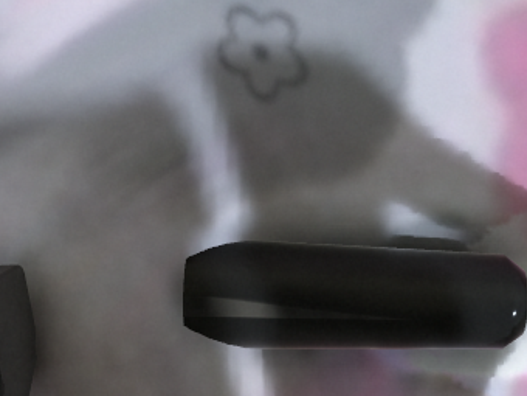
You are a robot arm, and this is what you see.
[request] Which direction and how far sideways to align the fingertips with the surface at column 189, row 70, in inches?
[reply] Left by 0.9 in.
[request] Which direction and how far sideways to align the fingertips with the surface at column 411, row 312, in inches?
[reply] Right by 0.4 in.
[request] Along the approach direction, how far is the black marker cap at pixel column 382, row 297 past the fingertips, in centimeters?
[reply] Approximately 0.6 cm.
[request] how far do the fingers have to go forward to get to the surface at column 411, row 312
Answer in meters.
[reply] Approximately 0.005 m.
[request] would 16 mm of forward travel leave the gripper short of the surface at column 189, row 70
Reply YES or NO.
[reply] YES.
